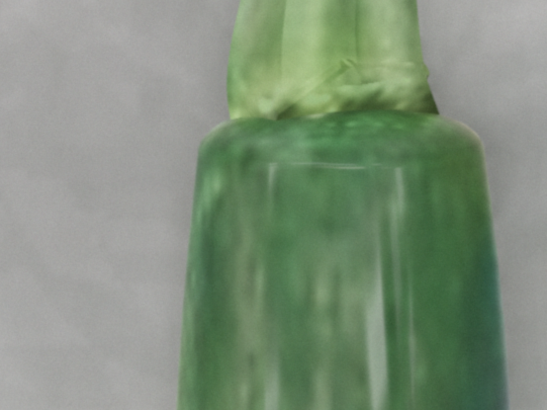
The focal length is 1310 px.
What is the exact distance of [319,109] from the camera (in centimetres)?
14.8

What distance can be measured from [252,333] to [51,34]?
6.7 cm

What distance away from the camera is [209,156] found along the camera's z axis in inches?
5.79

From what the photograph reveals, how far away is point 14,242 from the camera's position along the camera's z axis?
0.197 meters

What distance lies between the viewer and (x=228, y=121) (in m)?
0.154

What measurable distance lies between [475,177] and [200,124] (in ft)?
0.184

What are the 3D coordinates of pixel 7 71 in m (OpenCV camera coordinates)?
(-0.038, -0.019, 0.190)

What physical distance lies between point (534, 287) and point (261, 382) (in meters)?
0.067

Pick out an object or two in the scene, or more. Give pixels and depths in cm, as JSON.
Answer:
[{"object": "zucchini", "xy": [350, 365], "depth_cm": 13.9}]

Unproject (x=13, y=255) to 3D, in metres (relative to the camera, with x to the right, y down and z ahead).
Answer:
(-0.039, 0.008, 0.198)

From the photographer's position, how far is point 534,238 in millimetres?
192

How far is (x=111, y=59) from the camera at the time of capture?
0.189 metres

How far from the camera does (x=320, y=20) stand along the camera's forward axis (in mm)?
145

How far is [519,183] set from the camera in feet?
0.623
